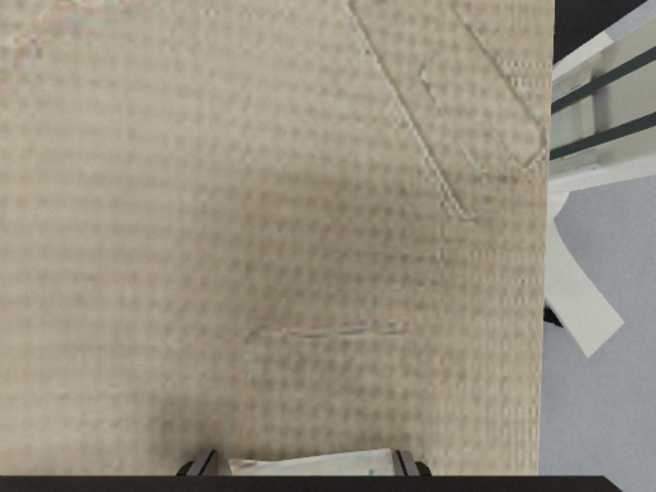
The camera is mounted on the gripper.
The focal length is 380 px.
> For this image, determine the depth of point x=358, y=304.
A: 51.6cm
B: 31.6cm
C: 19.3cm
C: 19.3cm
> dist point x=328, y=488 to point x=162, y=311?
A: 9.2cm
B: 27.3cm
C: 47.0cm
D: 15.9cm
D: 15.9cm
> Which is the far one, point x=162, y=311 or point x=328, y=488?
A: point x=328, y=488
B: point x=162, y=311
B: point x=162, y=311
